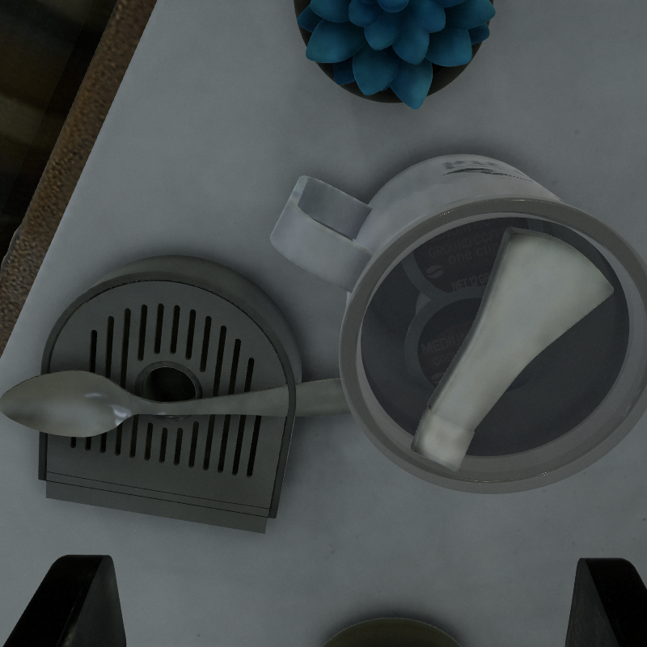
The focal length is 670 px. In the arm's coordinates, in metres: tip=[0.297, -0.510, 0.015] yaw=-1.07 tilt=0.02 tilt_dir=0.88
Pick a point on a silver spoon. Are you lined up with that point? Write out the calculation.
Silver spoon: at (54, 408)
Where the gripper would land: (352, 353)
Error right in the picture: about -0.126 m
Error up in the picture: about -0.059 m
Picture right, in the arm's axes = (cos(yaw), sin(yaw)) = (cos(-1.07), sin(-1.07)) = (0.480, -0.877)
Picture up, in the arm's axes = (-sin(yaw), cos(yaw)) = (0.877, 0.480)
Move = error right * picture right + error up * picture up = -0.126 * (0.480, -0.877) + (-0.059) * (0.877, 0.480) = (-0.112, 0.082) m
Target = tip + move = (0.297, -0.510) + (-0.112, 0.082) = (0.185, -0.428) m
Distance to move = sqrt((-0.112)^2 + 0.082^2) = 0.139 m
Lined up (within 0.02 m)? 0.139 >= 0.02, so no
